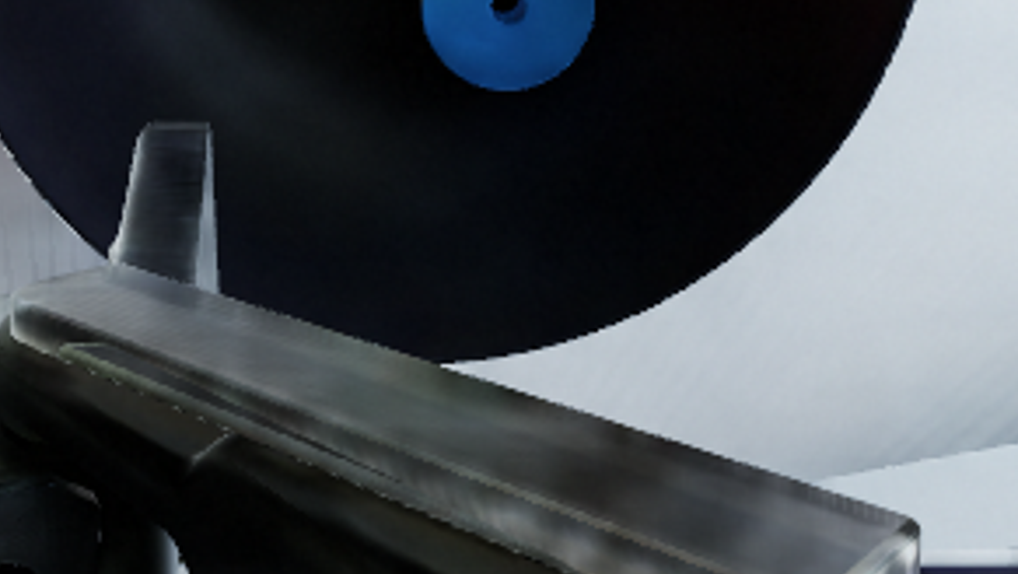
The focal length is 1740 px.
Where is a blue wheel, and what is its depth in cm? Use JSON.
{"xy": [536, 54], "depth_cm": 35.4}
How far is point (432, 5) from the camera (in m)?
0.35
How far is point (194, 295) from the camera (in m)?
0.11
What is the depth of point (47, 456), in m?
0.11
